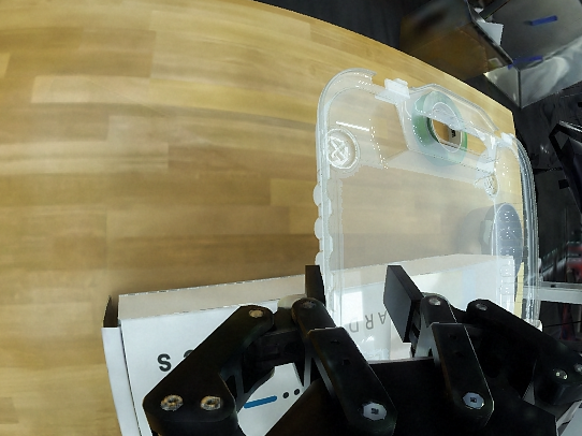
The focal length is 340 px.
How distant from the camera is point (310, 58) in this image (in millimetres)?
362

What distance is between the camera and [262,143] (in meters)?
0.326

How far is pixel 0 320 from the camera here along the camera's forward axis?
19.8cm

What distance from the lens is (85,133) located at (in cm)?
24.7

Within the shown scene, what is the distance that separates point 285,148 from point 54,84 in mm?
230

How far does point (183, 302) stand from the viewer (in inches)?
7.89

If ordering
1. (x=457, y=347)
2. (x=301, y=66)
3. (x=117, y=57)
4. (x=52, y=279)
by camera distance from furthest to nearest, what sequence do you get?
1. (x=301, y=66)
2. (x=117, y=57)
3. (x=52, y=279)
4. (x=457, y=347)

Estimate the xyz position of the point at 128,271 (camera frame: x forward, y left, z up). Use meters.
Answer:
(0.258, 0.134, -0.042)

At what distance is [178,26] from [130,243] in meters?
0.215

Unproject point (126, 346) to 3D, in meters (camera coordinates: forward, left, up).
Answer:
(0.154, 0.086, -0.065)

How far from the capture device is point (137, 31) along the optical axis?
271mm

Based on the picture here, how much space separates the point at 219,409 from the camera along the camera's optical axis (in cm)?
6.9

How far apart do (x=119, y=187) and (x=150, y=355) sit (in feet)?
0.513

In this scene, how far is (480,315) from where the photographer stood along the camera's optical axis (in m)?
0.109

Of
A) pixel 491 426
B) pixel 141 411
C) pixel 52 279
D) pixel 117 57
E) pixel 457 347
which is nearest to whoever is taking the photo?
pixel 491 426

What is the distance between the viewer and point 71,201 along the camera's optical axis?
239 millimetres

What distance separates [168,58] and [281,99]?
0.122 m

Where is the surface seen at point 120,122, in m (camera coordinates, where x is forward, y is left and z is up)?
(0.262, 0.145, 0.085)

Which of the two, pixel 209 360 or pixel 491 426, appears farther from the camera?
pixel 209 360

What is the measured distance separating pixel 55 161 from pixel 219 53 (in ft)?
0.607

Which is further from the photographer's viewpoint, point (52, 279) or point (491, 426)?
point (52, 279)

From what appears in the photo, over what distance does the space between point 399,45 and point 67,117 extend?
166.8 cm

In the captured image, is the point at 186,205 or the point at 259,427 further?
the point at 186,205
